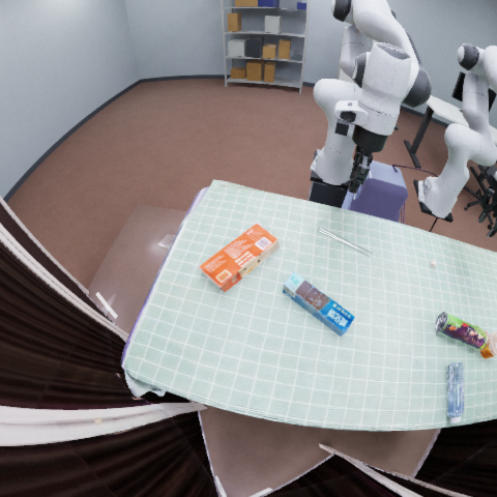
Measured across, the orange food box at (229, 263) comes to 3.8 in.
